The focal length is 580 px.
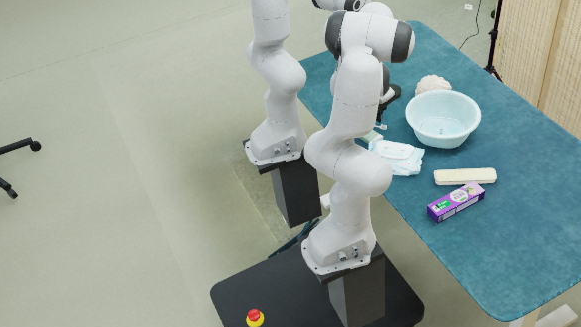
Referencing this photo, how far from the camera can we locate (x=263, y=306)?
2.34 metres

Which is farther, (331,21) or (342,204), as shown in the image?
(342,204)

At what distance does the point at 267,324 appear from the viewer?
7.478ft

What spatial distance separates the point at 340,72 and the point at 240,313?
1.31m

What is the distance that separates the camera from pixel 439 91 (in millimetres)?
2063

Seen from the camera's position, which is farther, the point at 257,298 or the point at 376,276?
the point at 257,298

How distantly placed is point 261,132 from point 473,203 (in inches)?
29.17

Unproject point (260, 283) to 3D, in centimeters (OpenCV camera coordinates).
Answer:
(-12.3, 49.2, 241.6)

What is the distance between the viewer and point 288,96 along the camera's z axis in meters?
1.84

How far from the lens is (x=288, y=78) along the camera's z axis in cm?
174.4

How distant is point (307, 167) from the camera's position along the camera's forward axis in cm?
210.0

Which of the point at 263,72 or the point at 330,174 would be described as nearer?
the point at 330,174

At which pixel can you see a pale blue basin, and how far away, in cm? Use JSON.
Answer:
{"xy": [451, 124], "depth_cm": 206.4}

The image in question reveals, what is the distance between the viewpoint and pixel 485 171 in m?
1.86

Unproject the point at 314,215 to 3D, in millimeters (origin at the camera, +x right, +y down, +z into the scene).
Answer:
(96, 205, 2289)

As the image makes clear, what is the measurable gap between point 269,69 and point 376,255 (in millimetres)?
646

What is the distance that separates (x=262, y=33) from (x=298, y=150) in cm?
46.8

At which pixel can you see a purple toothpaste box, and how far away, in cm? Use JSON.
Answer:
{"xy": [457, 201], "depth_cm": 176.5}

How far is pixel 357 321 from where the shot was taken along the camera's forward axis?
1.91 m
